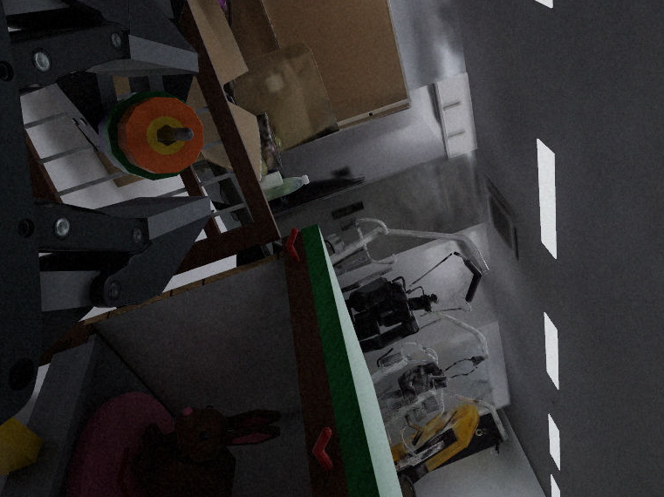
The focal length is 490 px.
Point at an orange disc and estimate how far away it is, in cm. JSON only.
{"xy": [151, 112], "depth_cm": 18.9}
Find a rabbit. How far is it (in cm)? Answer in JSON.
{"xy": [178, 473], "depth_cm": 28.8}
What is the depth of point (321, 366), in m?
0.24
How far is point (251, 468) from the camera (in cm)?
39.0
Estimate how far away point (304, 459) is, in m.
0.39
